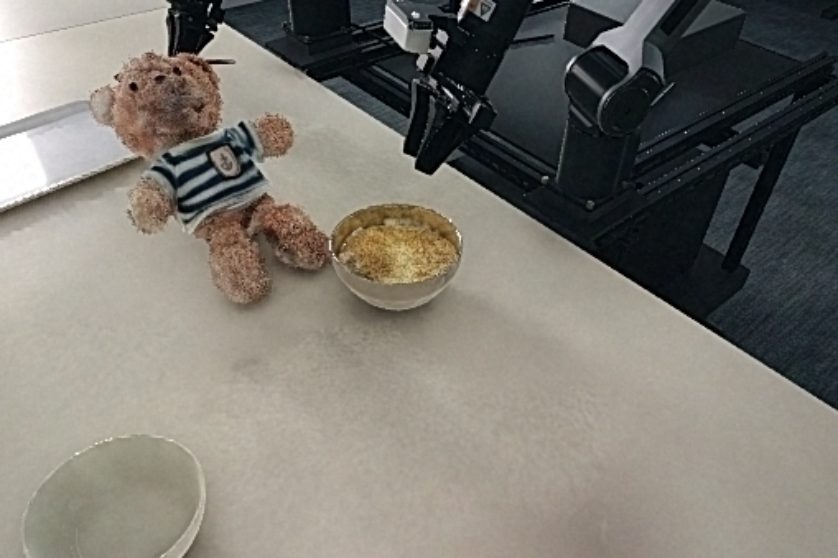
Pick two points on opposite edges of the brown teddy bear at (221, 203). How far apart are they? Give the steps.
Physical size: about 27.7 cm
Opposite edges: (169, 57), (256, 301)
Size in pixels = sqrt((256 - 169)^2 + (301 - 57)^2) = 259 px
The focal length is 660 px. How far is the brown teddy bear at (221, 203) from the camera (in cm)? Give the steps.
Distance = focal length * physical size / size in pixels = 660 * 27.7 / 259 = 70.6 cm
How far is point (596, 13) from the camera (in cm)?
120.0
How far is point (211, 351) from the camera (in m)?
0.655
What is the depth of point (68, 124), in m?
0.938
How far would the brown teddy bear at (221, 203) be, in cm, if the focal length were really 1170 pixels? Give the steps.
Distance = focal length * physical size / size in pixels = 1170 * 27.7 / 259 = 125.1 cm
